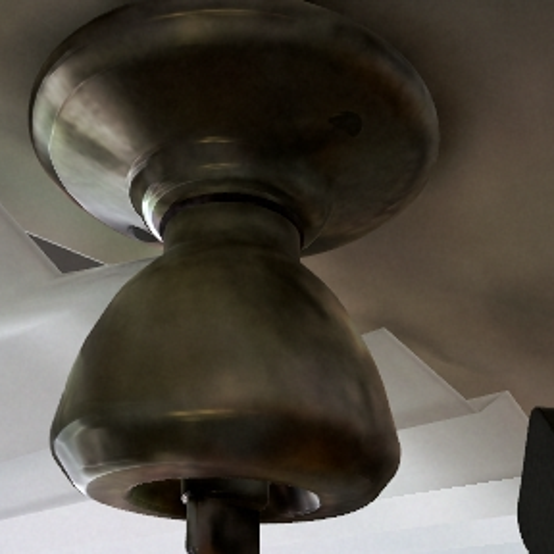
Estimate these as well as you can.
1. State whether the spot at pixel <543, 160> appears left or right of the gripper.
Right.
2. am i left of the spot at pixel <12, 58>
Nope.
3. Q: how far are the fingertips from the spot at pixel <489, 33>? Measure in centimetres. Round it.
Approximately 7 centimetres.
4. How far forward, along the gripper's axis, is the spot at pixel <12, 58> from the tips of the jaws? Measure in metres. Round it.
Approximately 0.01 metres.
